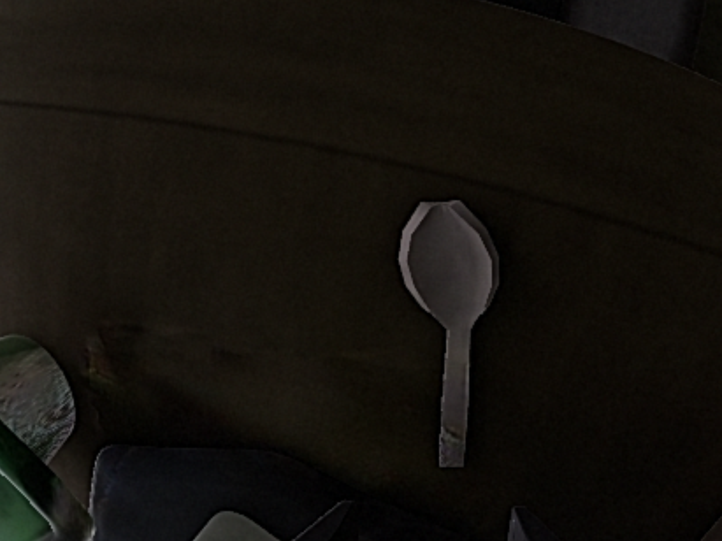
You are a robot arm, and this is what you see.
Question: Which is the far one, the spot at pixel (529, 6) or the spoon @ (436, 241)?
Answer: My answer is the spot at pixel (529, 6).

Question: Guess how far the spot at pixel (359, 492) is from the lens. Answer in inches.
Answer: The camera is 8.3in from the spot at pixel (359, 492).

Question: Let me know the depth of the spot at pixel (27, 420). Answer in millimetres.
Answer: About 184mm from the camera.

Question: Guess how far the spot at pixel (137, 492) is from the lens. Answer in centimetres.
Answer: I'd say 22.7cm.

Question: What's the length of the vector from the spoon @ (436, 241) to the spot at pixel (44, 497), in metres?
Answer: About 0.165m apart.

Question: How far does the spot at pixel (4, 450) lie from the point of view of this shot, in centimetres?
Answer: I'd estimate 14.1cm.

